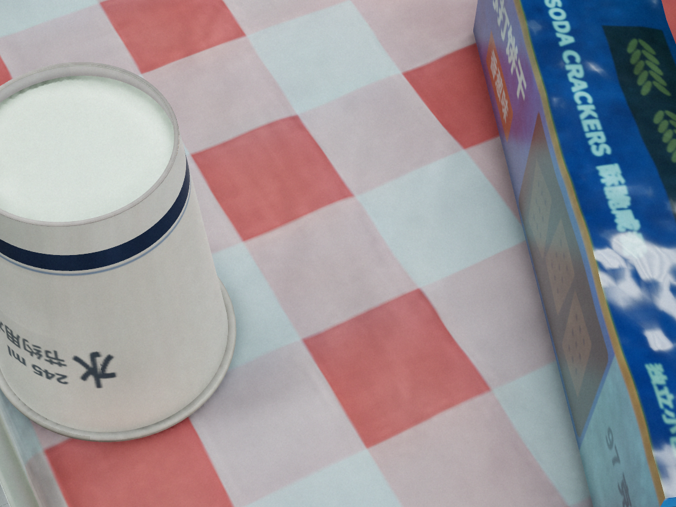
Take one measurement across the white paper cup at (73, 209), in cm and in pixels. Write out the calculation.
Actual size ≈ 10.5 cm
Opposite edges: (31, 70), (142, 437)
Size in pixels = √((142 − 31)² + (437 − 70)²) = 383 px
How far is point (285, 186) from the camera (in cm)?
40.1
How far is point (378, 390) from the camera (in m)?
0.358
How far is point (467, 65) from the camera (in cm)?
43.1
